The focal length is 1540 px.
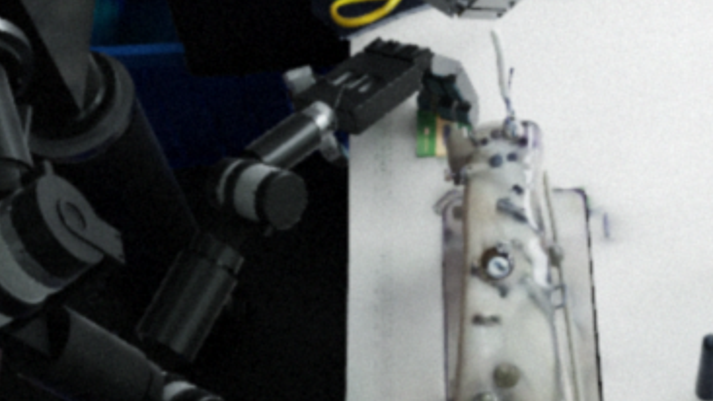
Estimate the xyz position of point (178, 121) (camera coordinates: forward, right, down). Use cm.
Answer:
(257.1, -29.8, -13.2)

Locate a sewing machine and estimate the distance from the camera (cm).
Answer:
(515, 398), 157.9 cm

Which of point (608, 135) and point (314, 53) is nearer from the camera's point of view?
point (608, 135)

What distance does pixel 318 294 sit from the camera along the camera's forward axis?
2.367m

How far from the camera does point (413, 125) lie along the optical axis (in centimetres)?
206.4

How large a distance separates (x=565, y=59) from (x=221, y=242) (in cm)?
61.5

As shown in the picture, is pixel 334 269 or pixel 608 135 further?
pixel 334 269

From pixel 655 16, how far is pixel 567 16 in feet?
0.381

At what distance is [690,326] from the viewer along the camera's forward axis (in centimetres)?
183.9

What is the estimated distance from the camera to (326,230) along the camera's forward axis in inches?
95.61

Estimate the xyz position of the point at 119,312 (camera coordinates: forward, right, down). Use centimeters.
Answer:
(240.9, -37.3, 17.6)

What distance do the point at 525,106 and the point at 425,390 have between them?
430 mm

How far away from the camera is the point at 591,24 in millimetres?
2108

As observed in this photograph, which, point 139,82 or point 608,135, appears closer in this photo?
point 608,135

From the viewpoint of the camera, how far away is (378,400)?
185.1 centimetres

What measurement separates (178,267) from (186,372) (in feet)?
2.146

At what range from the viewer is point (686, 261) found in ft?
6.191

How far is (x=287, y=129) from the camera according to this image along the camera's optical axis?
181.6cm
